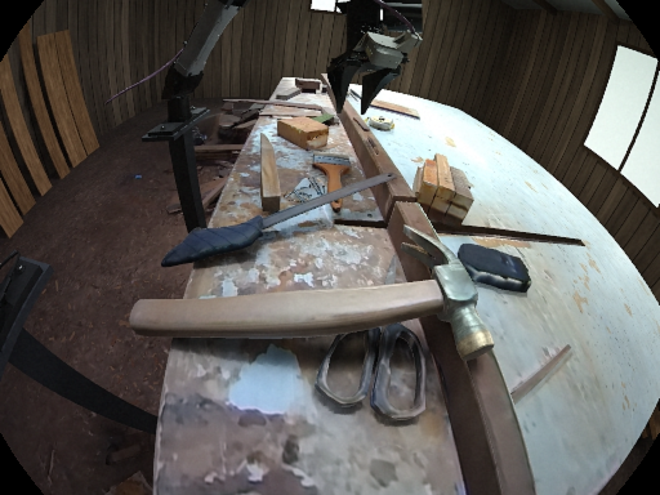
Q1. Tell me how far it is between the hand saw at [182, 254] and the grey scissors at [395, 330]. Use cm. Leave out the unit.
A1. 22.6

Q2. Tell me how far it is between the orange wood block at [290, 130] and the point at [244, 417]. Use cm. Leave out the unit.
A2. 50.4

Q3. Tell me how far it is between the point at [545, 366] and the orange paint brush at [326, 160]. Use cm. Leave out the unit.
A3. 45.4

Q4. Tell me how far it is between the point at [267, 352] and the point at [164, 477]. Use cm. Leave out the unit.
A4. 13.9

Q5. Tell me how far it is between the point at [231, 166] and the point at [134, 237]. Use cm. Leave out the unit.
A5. 78.6

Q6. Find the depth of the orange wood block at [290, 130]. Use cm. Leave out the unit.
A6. 50.1

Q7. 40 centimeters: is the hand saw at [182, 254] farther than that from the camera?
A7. No.

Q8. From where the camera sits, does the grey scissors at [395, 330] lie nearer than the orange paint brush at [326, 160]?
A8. Yes.

